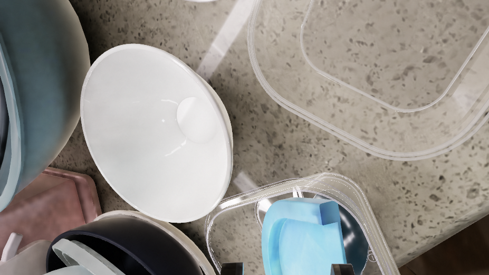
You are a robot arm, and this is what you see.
1. What would you say the width of the white bowl at (x=149, y=119) is (cm)?
12.8 cm
2. Is the white bowl at (x=149, y=119) nearer the camera than the clear tub at (x=378, y=67), or is it the reverse?
The clear tub
3. the depth at the small light plate at (x=99, y=266) (cm)?
25.2 cm
